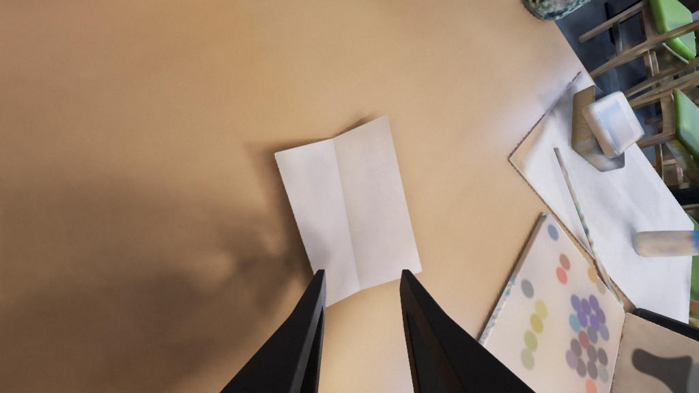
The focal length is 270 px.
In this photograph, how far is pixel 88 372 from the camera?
10.3 cm

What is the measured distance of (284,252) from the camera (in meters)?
0.141

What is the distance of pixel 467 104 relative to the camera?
22.9cm

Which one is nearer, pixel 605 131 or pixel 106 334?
pixel 106 334

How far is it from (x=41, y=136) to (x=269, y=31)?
0.404 feet

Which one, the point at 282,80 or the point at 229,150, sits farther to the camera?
the point at 282,80

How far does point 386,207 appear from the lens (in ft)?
0.533

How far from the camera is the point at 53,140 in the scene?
0.370ft

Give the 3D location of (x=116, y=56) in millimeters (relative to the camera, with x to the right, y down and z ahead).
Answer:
(-112, -67, 129)

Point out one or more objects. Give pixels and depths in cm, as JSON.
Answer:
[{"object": "white paper sheet", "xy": [646, 284], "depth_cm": 28.3}, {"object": "small bottle", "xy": [684, 239], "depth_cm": 25.7}, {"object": "small rounded rectangular box", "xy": [614, 132], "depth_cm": 26.0}, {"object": "long thin strip", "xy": [558, 154], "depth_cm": 26.4}]

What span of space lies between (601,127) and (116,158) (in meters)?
0.373

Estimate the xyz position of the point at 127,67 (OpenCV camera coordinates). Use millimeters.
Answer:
(-108, -63, 130)

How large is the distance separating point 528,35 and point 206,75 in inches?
13.16

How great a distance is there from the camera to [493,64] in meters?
0.257

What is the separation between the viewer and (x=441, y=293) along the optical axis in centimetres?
17.7

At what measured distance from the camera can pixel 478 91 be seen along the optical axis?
0.239m

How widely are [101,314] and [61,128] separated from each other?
3.18 inches

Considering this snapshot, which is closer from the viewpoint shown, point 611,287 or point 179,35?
point 179,35
